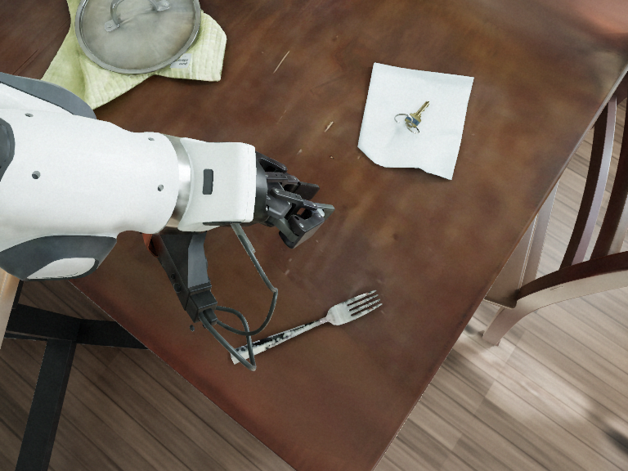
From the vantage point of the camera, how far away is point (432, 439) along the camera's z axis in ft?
4.076

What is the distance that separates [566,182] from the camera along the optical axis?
1.435 meters

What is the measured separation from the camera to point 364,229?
0.626 metres

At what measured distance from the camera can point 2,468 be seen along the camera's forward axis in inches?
49.73

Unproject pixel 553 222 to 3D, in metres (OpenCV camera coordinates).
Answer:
(0.726, -0.041, 1.400)

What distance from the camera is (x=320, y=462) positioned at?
547mm

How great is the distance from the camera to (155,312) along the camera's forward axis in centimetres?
60.4

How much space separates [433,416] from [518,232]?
812mm

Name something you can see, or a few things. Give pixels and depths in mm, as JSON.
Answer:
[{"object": "fork", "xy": [342, 316], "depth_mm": 592}, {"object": "green towel", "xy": [99, 91], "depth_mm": 677}, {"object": "white napkin", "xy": [447, 99], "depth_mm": 676}, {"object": "key", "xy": [412, 118], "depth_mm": 652}]

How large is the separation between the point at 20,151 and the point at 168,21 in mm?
502

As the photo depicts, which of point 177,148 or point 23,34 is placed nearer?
point 177,148

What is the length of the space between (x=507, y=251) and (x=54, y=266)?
1.713ft

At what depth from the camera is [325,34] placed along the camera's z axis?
0.717 m

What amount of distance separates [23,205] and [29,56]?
22.02 inches

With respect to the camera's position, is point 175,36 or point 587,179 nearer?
point 175,36

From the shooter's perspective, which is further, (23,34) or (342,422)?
(23,34)

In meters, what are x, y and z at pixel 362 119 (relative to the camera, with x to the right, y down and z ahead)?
(0.071, -0.168, 0.673)

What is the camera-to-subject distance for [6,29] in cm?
74.1
